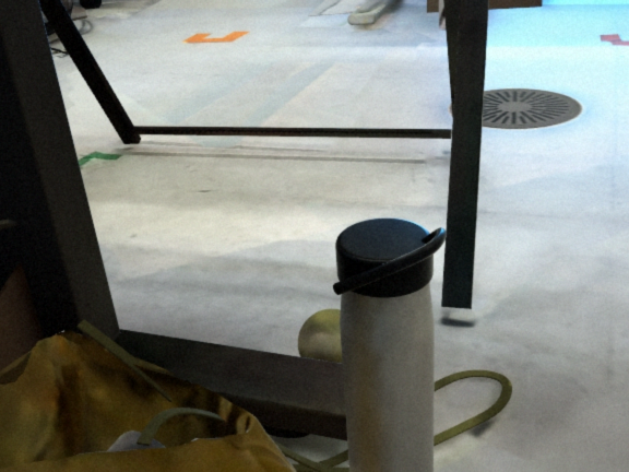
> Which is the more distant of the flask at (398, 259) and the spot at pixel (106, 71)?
The spot at pixel (106, 71).
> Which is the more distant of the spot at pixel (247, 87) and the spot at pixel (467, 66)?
The spot at pixel (247, 87).
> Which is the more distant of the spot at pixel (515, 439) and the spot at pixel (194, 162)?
The spot at pixel (194, 162).
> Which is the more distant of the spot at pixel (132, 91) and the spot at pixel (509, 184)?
The spot at pixel (132, 91).
